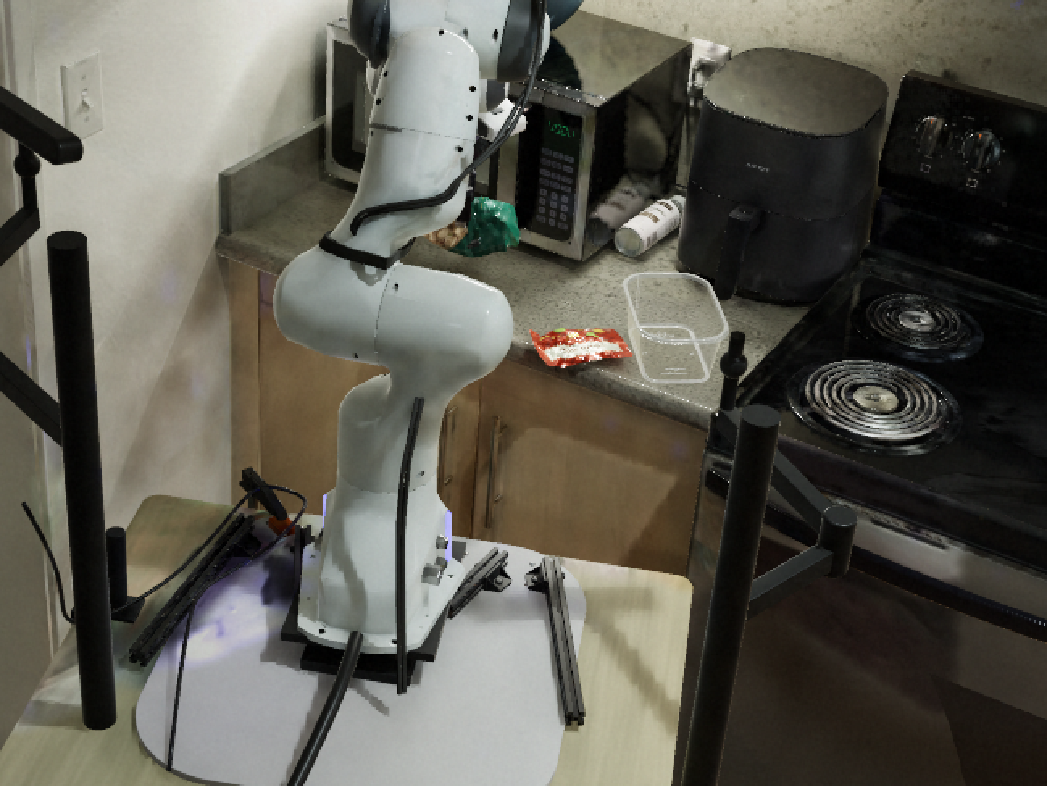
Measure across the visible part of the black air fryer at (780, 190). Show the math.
Real size ≈ 39.3 cm
Edges: (761, 303), (805, 53)
Size in pixels = √((805 - 761)² + (303 - 53)²) = 254 px
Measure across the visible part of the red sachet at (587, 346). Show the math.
Real size ≈ 12.9 cm
Edges: (535, 349), (625, 344)
Size in pixels = √((625 - 535)² + (349 - 344)²) = 90 px
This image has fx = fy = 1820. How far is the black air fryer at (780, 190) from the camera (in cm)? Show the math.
Distance from the camera = focal length · real size / size in pixels = 1820 · 39.3 / 254 = 281.6 cm
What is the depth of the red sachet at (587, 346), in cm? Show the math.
Distance from the camera = focal length · real size / size in pixels = 1820 · 12.9 / 90 = 260.9 cm
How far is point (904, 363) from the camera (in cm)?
253.3
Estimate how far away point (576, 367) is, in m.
2.548
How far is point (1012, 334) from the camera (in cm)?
263.3
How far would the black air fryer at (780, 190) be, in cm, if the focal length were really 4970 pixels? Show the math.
Distance from the camera = focal length · real size / size in pixels = 4970 · 39.3 / 254 = 769.0 cm
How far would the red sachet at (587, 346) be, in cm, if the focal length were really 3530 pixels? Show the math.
Distance from the camera = focal length · real size / size in pixels = 3530 · 12.9 / 90 = 506.0 cm
